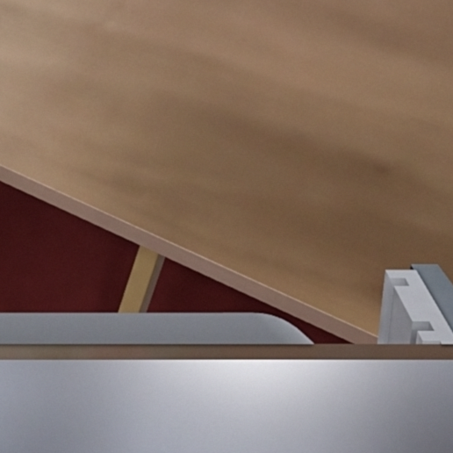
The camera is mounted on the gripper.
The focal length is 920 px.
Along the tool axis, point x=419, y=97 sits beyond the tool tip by 0.310m.
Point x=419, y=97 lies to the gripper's right.
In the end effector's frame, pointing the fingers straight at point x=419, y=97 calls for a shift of 0.146m right and 0.080m down.
